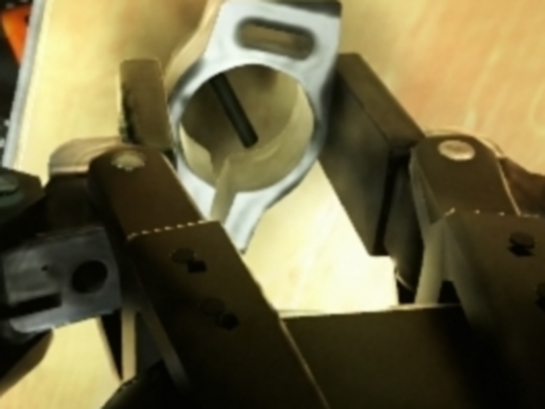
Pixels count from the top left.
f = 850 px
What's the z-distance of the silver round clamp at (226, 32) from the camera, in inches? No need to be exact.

Maybe 6 inches.

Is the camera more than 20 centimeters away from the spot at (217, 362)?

no

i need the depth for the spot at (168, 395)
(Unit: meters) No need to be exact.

I'd estimate 0.09 meters.

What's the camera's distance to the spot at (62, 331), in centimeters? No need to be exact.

The spot at (62, 331) sits about 20 centimeters away.

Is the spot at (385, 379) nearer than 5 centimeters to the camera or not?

no

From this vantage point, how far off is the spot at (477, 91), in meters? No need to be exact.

The camera is 0.19 meters from the spot at (477, 91).

